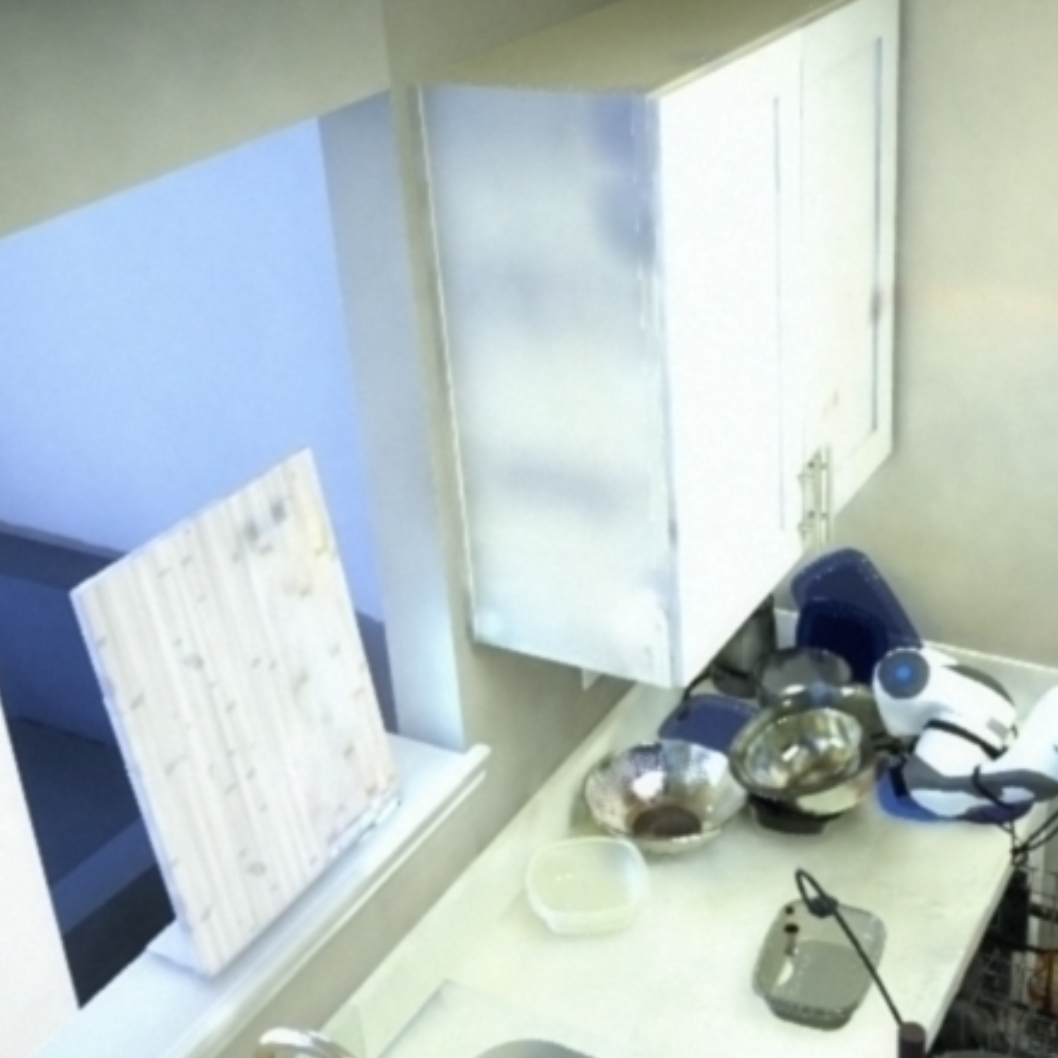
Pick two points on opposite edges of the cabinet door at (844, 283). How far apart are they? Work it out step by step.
Physical size ≈ 76.0 cm
Endpoints: (844, 0), (844, 506)
Size in the image = 506 - 0 = 506 px
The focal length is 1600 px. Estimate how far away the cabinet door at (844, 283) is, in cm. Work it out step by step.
Distance = focal length · physical size / size in the image = 1600 · 76.0 / 506 = 240.3 cm
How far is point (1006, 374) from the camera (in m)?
2.503
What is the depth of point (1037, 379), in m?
2.480
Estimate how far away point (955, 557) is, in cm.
268.0
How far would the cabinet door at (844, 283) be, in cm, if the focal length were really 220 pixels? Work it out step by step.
Distance = focal length · physical size / size in the image = 220 · 76.0 / 506 = 33.0 cm
